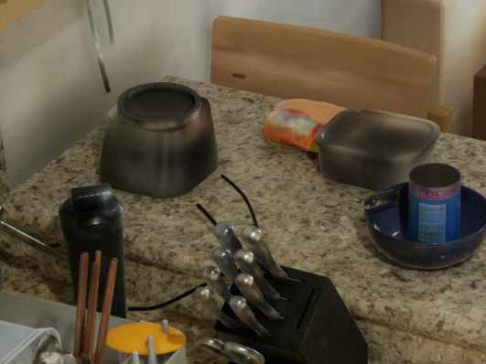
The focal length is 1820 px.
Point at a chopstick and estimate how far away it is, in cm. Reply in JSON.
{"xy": [90, 305], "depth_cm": 224.6}
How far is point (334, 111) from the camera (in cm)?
284.7
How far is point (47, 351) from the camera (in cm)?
220.9
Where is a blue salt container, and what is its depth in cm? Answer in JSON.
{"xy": [438, 183], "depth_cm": 248.2}
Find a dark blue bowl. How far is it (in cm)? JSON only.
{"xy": [476, 208], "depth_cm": 258.6}
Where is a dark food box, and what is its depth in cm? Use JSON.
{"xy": [369, 148], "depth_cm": 270.5}
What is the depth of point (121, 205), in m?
2.549
